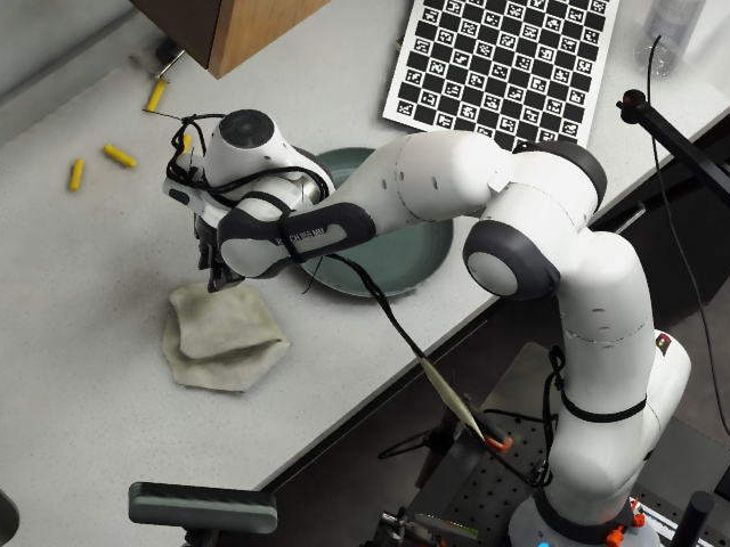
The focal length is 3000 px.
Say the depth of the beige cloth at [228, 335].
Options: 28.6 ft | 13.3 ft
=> 13.3 ft
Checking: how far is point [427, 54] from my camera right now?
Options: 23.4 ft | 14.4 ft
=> 14.4 ft
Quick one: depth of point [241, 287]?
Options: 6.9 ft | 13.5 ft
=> 13.5 ft
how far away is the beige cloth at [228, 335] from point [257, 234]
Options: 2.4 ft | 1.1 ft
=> 1.1 ft
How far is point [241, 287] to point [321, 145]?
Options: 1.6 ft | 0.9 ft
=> 0.9 ft
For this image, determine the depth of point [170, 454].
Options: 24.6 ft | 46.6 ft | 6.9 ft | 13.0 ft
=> 13.0 ft
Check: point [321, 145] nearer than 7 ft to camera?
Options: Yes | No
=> No
